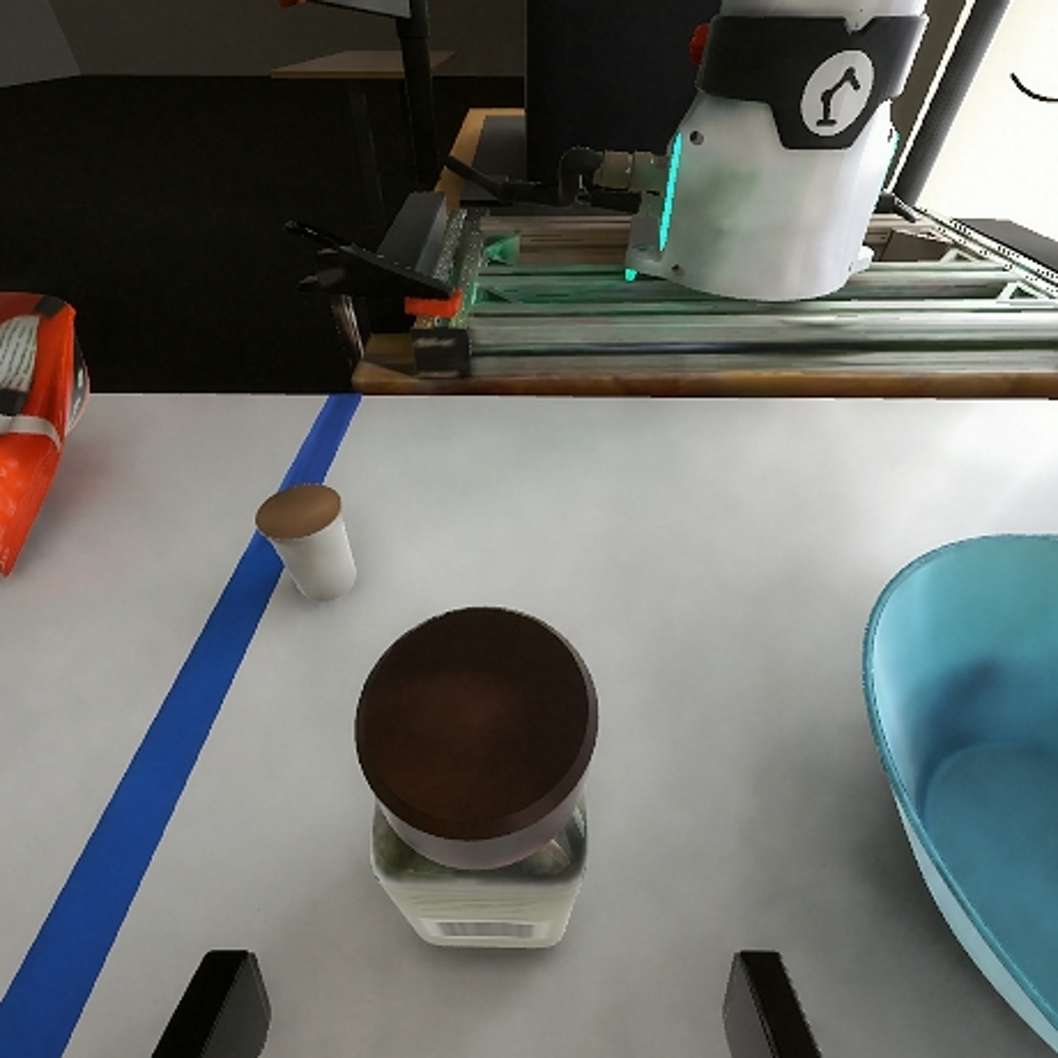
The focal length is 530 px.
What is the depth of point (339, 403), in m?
0.363
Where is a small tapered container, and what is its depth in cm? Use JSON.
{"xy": [307, 525], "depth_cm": 21.1}
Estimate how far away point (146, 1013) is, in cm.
14.4
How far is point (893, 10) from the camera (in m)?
0.273
